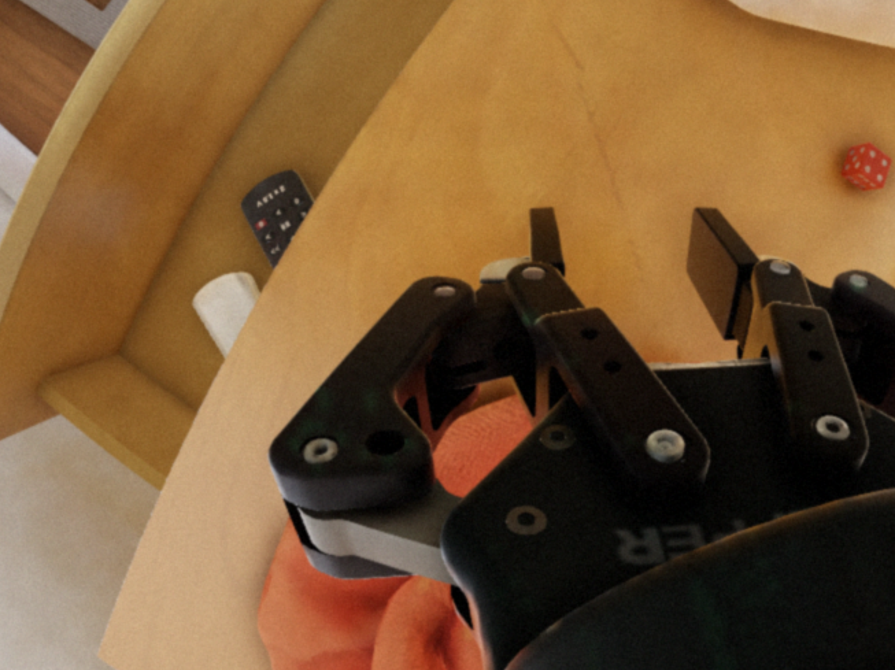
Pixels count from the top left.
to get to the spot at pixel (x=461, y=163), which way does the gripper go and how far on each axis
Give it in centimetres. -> left by 4.8; up by 0.8; forward by 4.5
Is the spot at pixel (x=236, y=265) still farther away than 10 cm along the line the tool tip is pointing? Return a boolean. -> true
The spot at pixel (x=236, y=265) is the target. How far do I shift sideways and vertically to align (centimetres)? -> left by 23.1; down by 11.5
